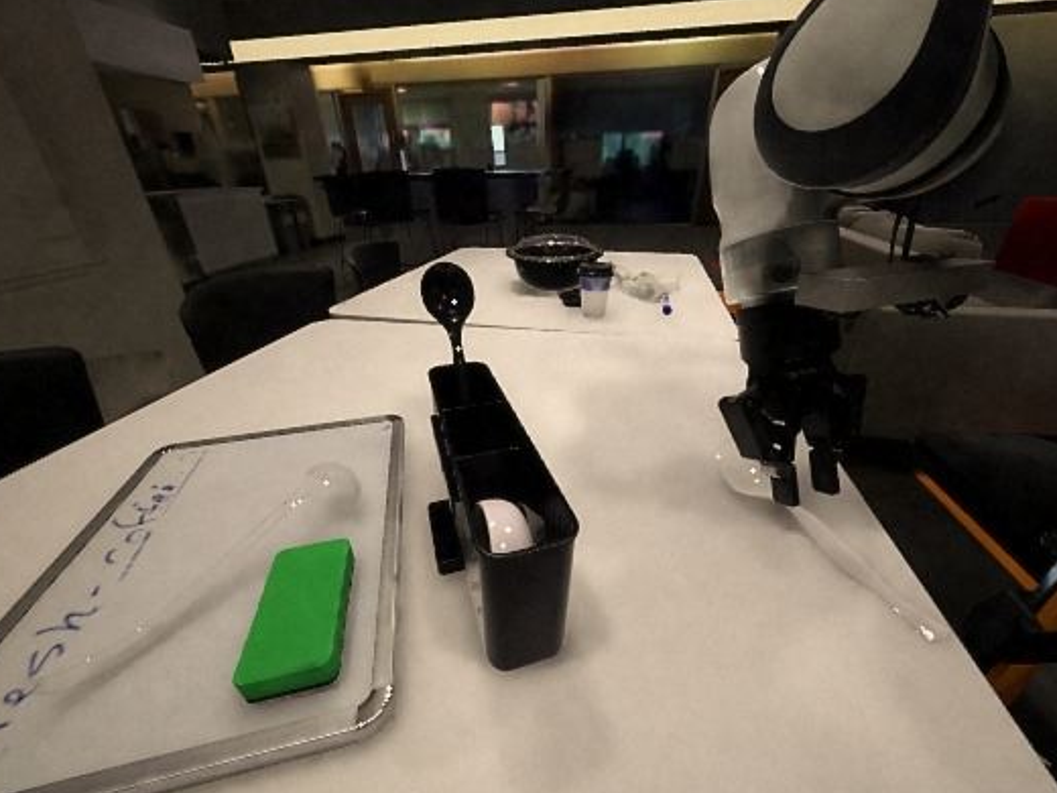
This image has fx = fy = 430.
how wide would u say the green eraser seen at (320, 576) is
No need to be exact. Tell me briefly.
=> Close to 6 centimetres.
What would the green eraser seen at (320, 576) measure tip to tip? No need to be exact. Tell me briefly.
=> I'd put the green eraser seen at (320, 576) at 10 centimetres.
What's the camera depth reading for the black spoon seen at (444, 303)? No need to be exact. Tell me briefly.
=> Roughly 47 centimetres from the viewpoint.
